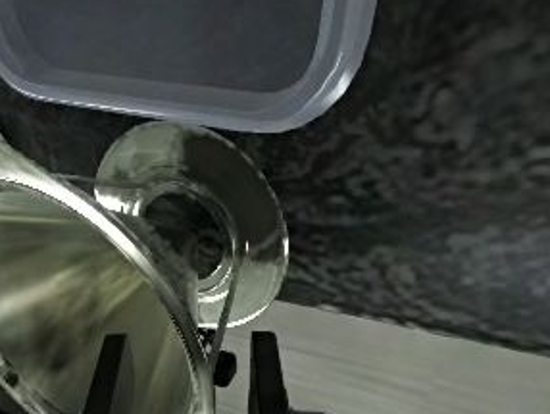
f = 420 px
**What's the straight distance from the spot at pixel (331,364) over to the cone-shaped coffee filter at (14,228) (centimeters)?**
Measured point to point, the spot at pixel (331,364) and the cone-shaped coffee filter at (14,228) are 126.7cm apart.

**Where along the depth axis is the spot at pixel (79,353), counting from the camera (centimeters)?**
The camera is separated from the spot at pixel (79,353) by 14.9cm.

**camera to the cone-shaped coffee filter at (14,228) distance pls
Use centimeters.**
The cone-shaped coffee filter at (14,228) has a depth from the camera of 12.9cm.

